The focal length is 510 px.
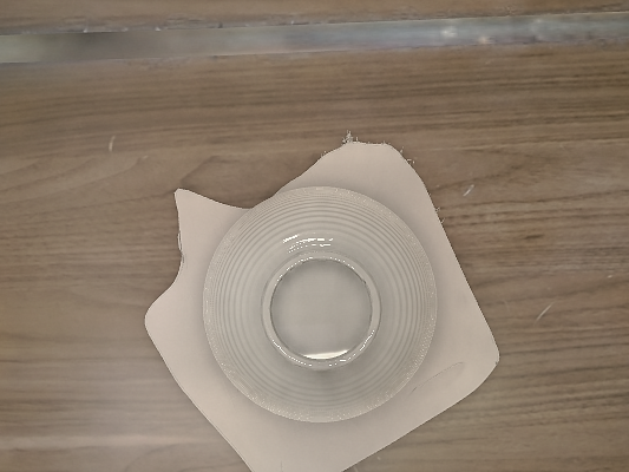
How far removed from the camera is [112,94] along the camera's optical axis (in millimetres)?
326

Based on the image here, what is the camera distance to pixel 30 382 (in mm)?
313

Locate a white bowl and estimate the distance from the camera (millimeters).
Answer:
[366, 300], 250 millimeters

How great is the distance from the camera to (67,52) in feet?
1.076

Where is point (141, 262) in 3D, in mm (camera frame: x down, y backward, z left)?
(16, -318, 106)

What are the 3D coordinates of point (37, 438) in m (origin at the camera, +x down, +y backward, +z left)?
(0.121, -0.311, 0.165)

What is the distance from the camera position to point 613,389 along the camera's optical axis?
12.23 inches

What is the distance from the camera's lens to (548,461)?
30.8 cm

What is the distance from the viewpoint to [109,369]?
0.314 meters

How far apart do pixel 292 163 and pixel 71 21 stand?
16.7 centimetres

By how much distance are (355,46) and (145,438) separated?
10.82 inches

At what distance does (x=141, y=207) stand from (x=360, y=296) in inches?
6.12

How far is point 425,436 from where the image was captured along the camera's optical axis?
12.18 inches

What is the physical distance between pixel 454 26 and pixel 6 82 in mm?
286

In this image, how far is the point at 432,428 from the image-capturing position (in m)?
0.310
